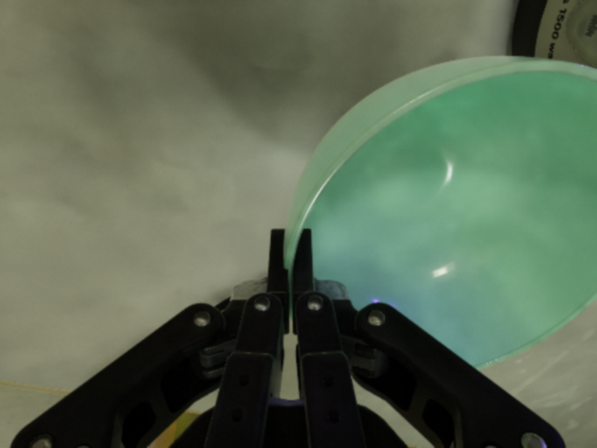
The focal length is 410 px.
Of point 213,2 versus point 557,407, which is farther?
point 557,407

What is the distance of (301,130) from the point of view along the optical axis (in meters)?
0.257

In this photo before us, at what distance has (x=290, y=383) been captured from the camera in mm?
424

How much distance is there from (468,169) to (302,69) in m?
0.108

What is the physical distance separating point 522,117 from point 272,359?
0.154 meters

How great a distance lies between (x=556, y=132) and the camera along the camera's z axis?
176 millimetres

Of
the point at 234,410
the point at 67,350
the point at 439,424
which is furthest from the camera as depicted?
the point at 67,350

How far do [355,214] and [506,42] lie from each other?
14.6 cm

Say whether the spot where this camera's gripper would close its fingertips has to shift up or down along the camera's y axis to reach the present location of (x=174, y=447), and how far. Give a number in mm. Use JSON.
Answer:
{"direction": "down", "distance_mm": 41}

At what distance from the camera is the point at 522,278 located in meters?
0.209

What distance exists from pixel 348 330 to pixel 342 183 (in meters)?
0.092

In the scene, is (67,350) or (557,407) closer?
(67,350)

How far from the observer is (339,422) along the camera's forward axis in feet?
0.298

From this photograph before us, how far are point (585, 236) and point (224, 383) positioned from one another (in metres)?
0.177

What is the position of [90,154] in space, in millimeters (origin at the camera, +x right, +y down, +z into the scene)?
(-124, -41, 243)

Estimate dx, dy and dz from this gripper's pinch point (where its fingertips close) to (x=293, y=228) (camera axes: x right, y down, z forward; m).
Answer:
(0.001, -0.009, -0.035)

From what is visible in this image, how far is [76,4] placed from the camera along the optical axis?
0.648 ft

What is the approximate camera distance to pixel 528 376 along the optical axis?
50.8cm

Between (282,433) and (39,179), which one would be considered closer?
(282,433)

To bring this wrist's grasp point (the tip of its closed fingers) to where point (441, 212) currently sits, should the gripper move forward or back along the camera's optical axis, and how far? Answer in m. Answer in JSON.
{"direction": "forward", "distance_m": 0.055}

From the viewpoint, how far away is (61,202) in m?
0.257

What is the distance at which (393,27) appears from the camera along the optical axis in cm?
23.0

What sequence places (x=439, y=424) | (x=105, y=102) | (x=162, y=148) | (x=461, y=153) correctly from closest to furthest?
(x=439, y=424) → (x=461, y=153) → (x=105, y=102) → (x=162, y=148)

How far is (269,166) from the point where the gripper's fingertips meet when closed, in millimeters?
111

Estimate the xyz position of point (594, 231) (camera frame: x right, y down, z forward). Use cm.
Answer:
(13.3, 0.3, 18.3)

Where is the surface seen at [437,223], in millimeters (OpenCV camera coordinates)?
(78, 0, 227)

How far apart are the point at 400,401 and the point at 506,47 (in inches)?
8.92
